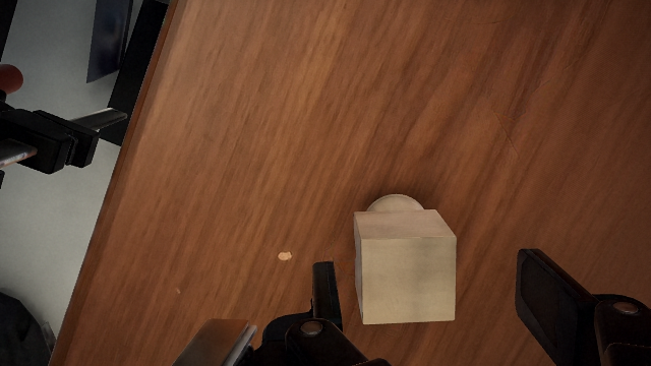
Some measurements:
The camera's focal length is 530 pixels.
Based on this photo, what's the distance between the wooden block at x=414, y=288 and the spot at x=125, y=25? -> 86.8 cm
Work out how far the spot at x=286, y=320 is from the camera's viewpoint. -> 13.1 cm
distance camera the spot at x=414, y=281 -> 16.9 cm
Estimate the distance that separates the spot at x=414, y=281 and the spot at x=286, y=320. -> 5.4 cm
